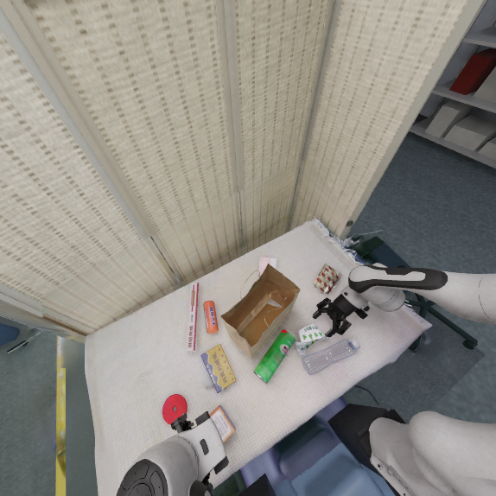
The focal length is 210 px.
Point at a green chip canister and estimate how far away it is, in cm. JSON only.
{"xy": [270, 358], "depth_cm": 83.3}
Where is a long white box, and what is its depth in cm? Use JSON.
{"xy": [193, 343], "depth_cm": 90.8}
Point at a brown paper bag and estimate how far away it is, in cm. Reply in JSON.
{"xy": [257, 318], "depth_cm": 98.2}
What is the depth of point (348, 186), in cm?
109.7
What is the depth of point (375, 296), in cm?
67.9
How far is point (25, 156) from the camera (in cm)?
50.4
